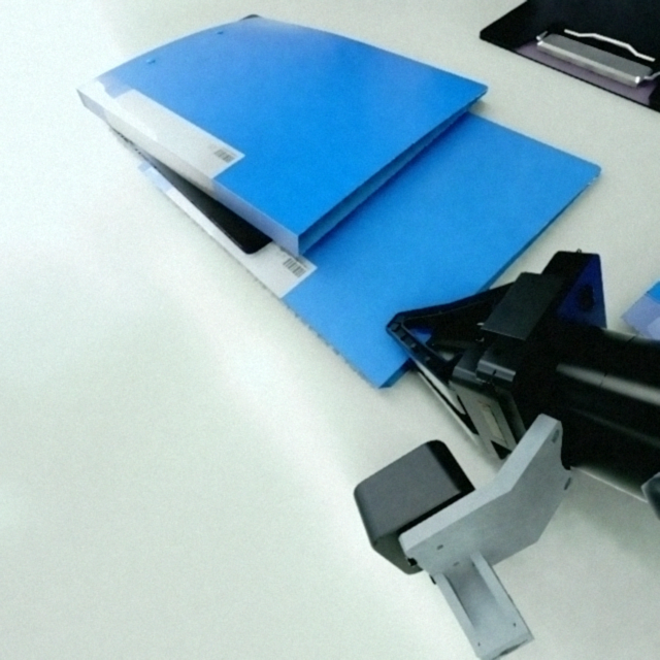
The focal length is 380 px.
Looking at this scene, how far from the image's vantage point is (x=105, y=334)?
11.46 inches

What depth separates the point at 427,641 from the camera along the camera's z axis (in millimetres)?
176

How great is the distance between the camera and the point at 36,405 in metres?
0.272

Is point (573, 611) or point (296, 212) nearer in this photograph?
point (573, 611)

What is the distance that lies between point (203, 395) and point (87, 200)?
0.841 ft

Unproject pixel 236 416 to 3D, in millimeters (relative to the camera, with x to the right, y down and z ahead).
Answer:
(-59, 55, 243)

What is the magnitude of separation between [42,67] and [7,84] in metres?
0.051

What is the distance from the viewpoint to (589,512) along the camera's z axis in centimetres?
18.8

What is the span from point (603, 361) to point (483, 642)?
10.5 centimetres

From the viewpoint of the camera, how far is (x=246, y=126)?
30.7cm

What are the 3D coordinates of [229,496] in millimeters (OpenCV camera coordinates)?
(-58, 96, 221)

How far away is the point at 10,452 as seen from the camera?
25.8 cm

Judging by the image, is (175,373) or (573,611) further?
(175,373)

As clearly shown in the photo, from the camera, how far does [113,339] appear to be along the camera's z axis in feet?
0.943

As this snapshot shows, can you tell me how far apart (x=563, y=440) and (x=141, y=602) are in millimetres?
222

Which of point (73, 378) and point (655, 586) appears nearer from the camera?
point (655, 586)

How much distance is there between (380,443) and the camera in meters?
0.220

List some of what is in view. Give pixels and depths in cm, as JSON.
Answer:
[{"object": "blue folder", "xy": [353, 120], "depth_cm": 30.2}]
